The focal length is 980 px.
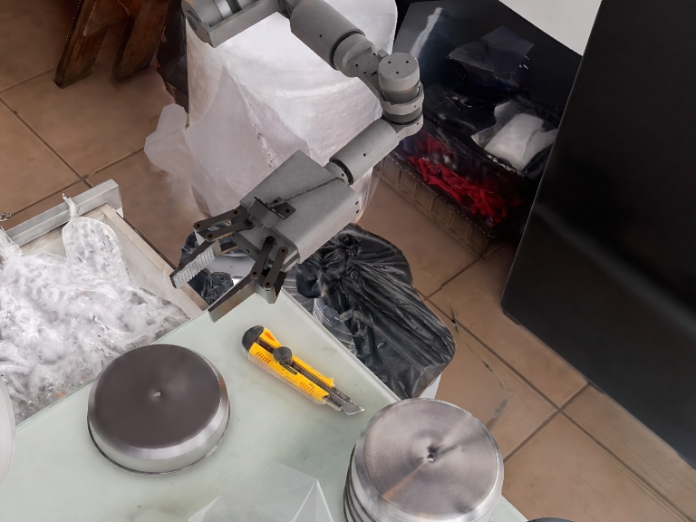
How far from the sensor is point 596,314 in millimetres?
2004

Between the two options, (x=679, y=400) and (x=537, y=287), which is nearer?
(x=679, y=400)

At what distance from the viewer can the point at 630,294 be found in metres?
1.906

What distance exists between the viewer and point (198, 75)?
2031 mm

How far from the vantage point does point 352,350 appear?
178.5 centimetres

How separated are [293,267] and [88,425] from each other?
2.106 ft

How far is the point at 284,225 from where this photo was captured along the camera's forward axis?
1066mm

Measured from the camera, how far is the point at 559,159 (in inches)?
73.91

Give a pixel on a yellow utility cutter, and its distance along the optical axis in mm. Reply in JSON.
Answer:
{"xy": [252, 343], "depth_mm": 1154}

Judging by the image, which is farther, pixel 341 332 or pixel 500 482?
pixel 341 332

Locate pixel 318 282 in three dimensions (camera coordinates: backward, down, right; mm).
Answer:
(-1698, 37, -51)

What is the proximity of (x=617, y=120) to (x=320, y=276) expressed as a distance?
59.0 cm

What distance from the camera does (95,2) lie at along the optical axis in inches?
99.66

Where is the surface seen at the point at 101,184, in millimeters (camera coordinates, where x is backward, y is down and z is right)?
(-1397, -109, -349)

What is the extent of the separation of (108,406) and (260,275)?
0.705 ft

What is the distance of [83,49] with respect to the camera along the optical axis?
260.0cm

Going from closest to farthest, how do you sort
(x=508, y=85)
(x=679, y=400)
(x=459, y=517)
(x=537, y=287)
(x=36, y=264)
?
(x=459, y=517) < (x=36, y=264) < (x=679, y=400) < (x=537, y=287) < (x=508, y=85)

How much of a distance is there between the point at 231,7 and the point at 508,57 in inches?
37.83

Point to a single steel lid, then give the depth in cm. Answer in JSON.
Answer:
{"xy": [183, 427], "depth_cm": 104.4}
